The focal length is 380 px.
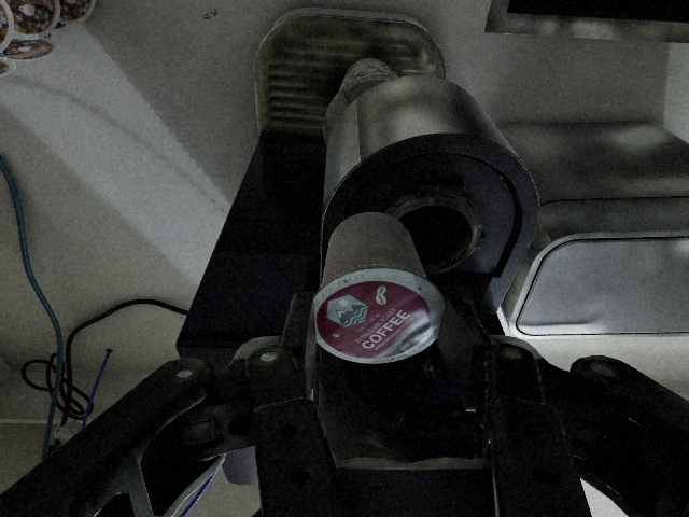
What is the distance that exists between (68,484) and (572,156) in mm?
461

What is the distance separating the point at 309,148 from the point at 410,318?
324mm

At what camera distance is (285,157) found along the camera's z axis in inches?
15.62

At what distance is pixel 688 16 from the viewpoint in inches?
16.66

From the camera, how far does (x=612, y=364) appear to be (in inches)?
3.48

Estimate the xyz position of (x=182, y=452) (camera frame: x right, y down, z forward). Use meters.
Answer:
(-0.037, 0.045, 0.088)

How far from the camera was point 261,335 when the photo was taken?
0.739 ft

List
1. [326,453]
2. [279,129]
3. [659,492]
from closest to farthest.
[326,453] < [659,492] < [279,129]

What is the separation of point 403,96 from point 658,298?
319 millimetres

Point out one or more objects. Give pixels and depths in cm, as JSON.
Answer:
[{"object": "blue cable", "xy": [9, 179], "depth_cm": 50.6}, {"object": "coffee pod", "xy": [393, 316], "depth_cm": 13.2}]

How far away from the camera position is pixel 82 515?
0.059m

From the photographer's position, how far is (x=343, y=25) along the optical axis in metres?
0.362

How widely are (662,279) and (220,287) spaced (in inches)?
14.64

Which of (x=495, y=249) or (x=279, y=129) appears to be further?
(x=279, y=129)

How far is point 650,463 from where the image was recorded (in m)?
0.082

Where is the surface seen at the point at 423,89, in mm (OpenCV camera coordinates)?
(45, -96, 215)

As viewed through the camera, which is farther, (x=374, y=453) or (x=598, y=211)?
(x=598, y=211)

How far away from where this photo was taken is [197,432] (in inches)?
3.36
